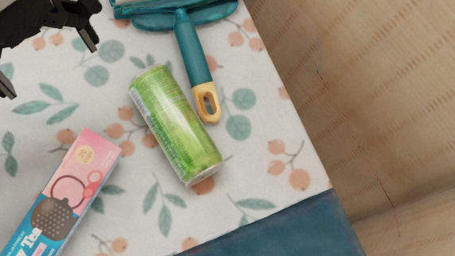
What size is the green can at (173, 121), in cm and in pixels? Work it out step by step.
True size ≈ 15.1 cm
Opposite edges: (142, 69), (207, 177)
Apparent size = √((207 − 142)² + (177 − 69)²) = 126 px
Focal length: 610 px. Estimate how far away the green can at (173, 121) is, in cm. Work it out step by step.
Depth = focal length × true size ÷ apparent size = 610 × 15.1 ÷ 126 = 73.1 cm
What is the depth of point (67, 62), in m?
0.767
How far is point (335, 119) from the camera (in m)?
1.120
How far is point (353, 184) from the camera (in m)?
1.189
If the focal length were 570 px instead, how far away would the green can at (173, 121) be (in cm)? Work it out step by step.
Depth = focal length × true size ÷ apparent size = 570 × 15.1 ÷ 126 = 68.3 cm
